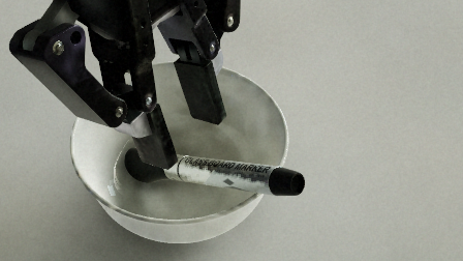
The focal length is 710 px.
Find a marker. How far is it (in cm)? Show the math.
Position in the image: (282, 184)
Endpoints: (233, 189), (236, 161)
Span in the image = sqrt((236 - 233)^2 + (189 - 161)^2) = 28 px
Actual span ≈ 1.5 cm
Distance from the camera = focal length * actual span / span in the image = 710 * 1.5 / 28 = 38.0 cm
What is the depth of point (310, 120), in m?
0.503
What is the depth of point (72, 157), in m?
0.405
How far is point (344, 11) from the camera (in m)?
0.582
